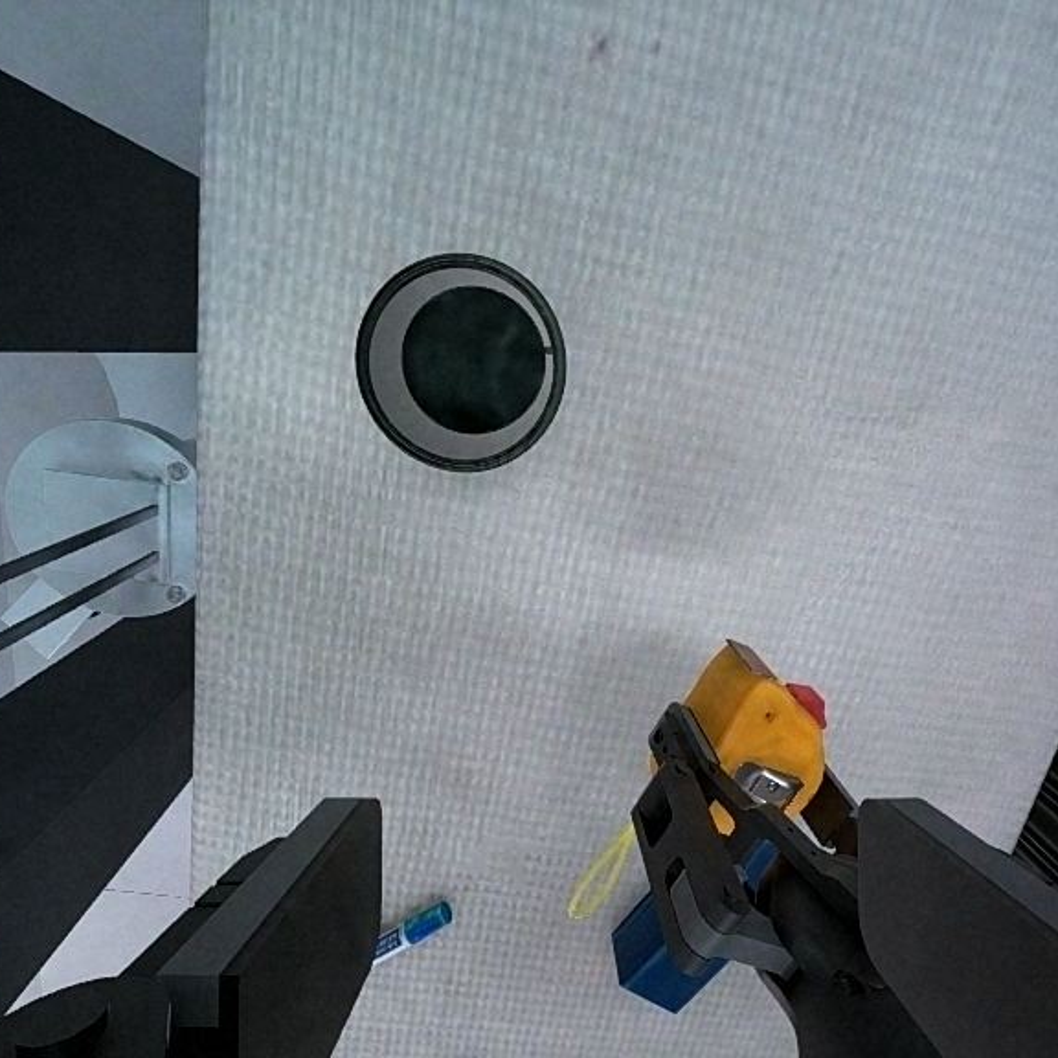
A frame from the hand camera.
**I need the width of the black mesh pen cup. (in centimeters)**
8.7

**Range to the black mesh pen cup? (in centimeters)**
33.6

